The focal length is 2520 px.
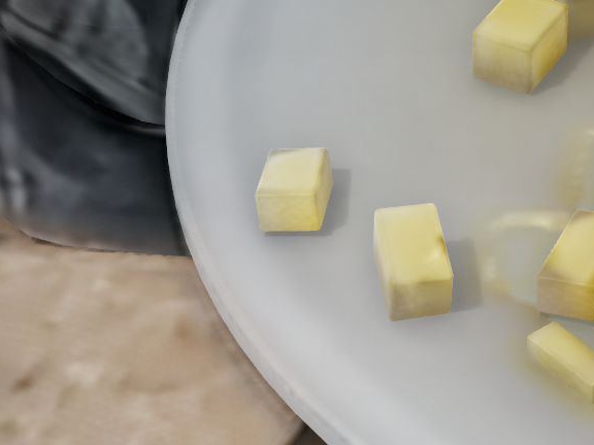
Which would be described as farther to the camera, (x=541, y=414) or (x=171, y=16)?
(x=171, y=16)

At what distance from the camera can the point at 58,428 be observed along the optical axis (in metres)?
0.479

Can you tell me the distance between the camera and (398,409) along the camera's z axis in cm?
46.1

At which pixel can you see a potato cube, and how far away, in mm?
[537,35], 523 mm

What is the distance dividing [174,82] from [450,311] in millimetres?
94

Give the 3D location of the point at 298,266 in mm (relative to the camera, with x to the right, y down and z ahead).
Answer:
(0, 9, 493)

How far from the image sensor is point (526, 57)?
52.1cm

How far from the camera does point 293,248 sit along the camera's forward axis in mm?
497

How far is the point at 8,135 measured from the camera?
527 mm

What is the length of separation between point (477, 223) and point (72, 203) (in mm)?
86

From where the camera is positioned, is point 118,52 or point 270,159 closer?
point 270,159

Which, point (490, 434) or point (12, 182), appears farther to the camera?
point (12, 182)

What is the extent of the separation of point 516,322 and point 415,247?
24 millimetres

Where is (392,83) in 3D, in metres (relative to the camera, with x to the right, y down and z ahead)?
(0.020, -0.029, 0.534)

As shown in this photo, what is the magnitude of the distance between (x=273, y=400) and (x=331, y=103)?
0.079 m

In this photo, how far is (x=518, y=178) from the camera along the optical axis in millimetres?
508

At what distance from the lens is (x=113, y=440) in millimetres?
475

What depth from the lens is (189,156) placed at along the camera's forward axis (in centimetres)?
52.1
